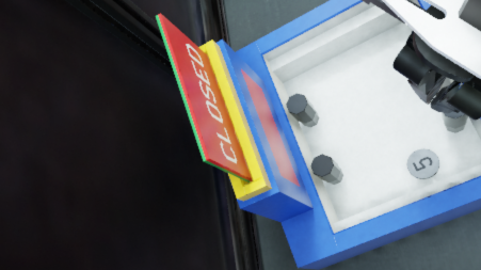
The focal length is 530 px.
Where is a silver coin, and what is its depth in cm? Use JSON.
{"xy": [422, 160], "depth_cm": 44.9}
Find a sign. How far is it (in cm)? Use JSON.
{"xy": [193, 59], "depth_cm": 34.4}
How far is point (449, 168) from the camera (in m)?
0.443
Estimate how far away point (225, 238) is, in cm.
52.3
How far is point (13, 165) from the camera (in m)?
0.272
